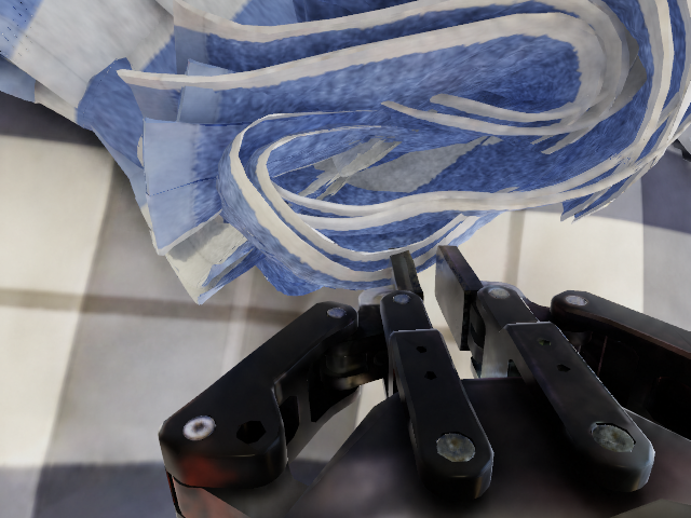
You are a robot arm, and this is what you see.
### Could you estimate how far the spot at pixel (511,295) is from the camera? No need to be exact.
13 cm

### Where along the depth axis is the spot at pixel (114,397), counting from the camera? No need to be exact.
23 cm

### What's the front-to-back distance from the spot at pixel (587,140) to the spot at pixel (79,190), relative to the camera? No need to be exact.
6 cm

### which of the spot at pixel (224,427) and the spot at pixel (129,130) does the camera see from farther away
the spot at pixel (129,130)

